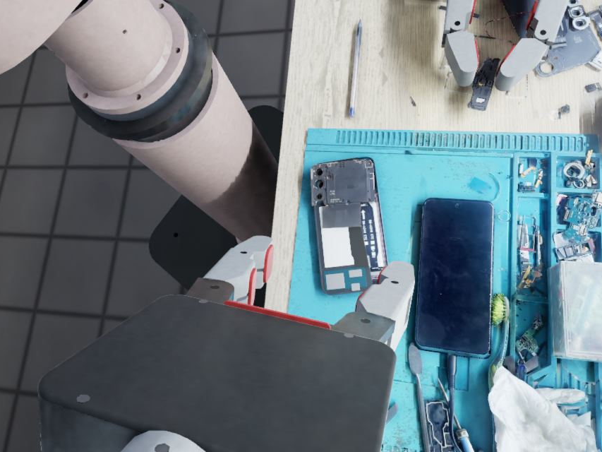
does the camera sit more than 21 centimeters from the circuit board located at 578,229
Answer yes or no. Yes.
what depth is the black phone located at 444,325 at
In centimetres, please. 49.1 centimeters.
Could you figure out which of the clear parts box located at 556,336 and the black speaker module located at 483,77 is farther away? The black speaker module.
How far from the camera would you say the open phone located at 353,267 is (centimetres)? 53.0 centimeters.
what is distance of the point at 24,142 to the camera
In centimetres, please. 164.0 centimeters.
Estimate depth: the point at 57,148. In centimetres, please. 160.5 centimeters.
